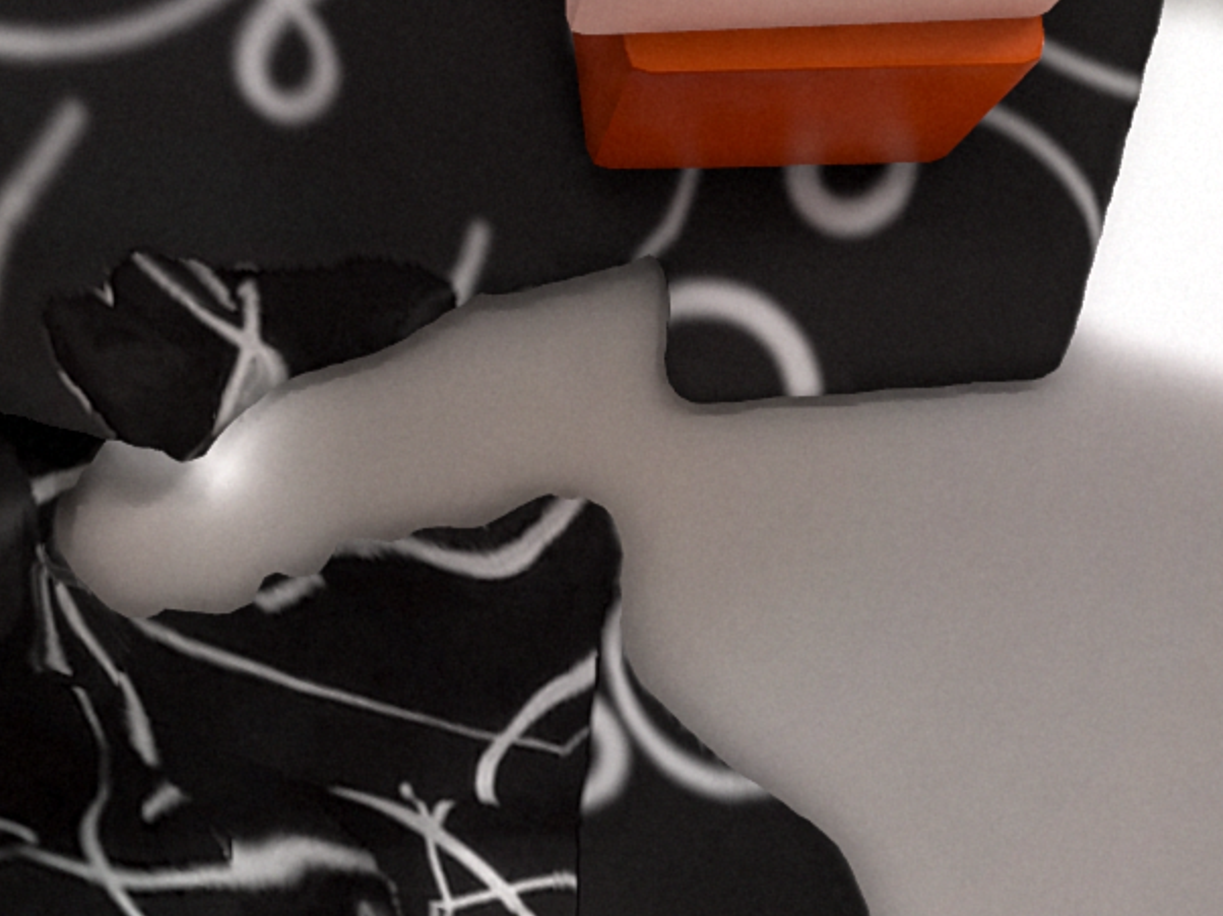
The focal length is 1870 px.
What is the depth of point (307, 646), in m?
0.330
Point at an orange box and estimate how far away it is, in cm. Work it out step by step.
Location: (681, 78)
Edge pixels: (581, 102), (1013, 87)
Size in pixels = sqrt((1013 - 581)^2 + (102 - 87)^2) = 432 px
Physical size: about 7.1 cm
Depth = focal length * physical size / size in pixels = 1870 * 7.1 / 432 = 30.7 cm
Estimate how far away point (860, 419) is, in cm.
34.7
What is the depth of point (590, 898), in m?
0.328
